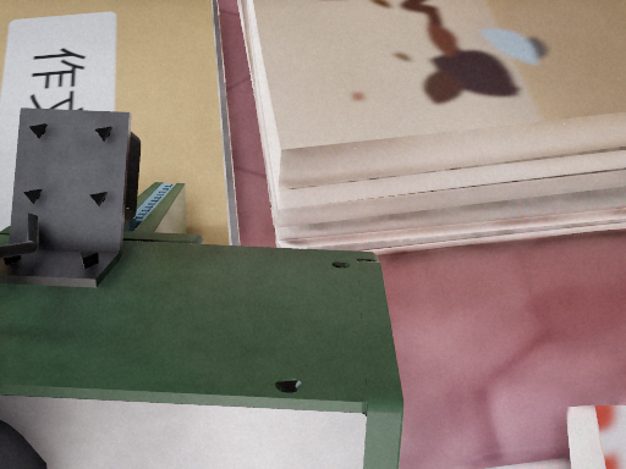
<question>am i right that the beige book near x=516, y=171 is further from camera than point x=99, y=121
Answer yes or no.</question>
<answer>Yes.</answer>
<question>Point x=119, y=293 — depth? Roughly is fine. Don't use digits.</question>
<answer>Fourteen centimetres.</answer>
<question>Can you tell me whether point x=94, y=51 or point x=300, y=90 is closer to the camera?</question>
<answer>Point x=300, y=90.</answer>
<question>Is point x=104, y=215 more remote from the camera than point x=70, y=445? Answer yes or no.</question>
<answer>Yes.</answer>
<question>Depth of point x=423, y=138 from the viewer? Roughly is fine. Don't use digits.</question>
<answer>Twenty-three centimetres.</answer>
